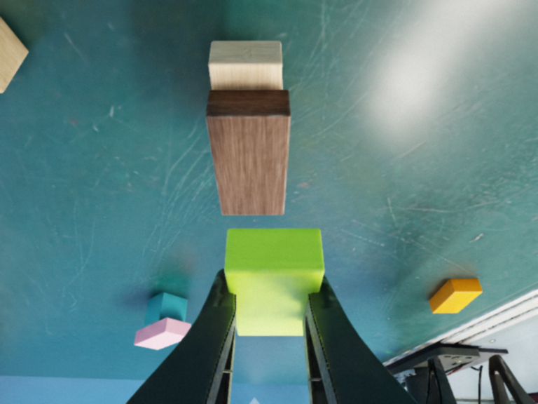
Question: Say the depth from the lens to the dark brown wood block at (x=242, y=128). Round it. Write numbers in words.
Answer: thirteen centimetres

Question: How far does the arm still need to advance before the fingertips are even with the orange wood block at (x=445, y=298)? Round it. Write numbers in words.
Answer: sixteen centimetres

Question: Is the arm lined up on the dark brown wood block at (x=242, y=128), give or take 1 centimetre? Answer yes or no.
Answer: no

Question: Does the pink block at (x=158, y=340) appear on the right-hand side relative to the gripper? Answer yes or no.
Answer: no

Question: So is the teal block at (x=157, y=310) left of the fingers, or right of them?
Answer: left

